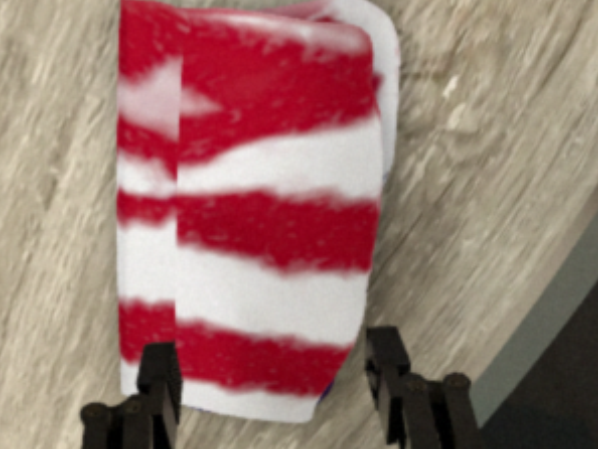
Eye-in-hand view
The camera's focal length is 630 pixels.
[request] Judging by depth only, is pixel (194,220) nearer to the viewer than pixel (510,264)? True or false?
[reply] True.
[request] How far does pixel (21,429) lie from the point of view of this shot (cm)? Digits only.
[reply] 34.0
[request] How far are pixel (21,429) and pixel (387,437) from each other (cm)? Digits only.
[reply] 26.9
[request] Pixel (510,264) and pixel (200,387): distance (cm)? Digits only.
[reply] 17.1
[request] Not the pixel distance, the real one: how far is pixel (194,220) from pixel (403,254) (cm)? Digits only.
[reply] 10.3
[request] What's the depth of pixel (200,387) in this frame (cm)? Digits only.
[reply] 31.8
[request] From this vantage point, how far off is pixel (403,254) (cm)? Digits only.
[reply] 30.5
[request] Quick one: depth of pixel (387,437) (cm)? Digits only.
[reply] 15.9
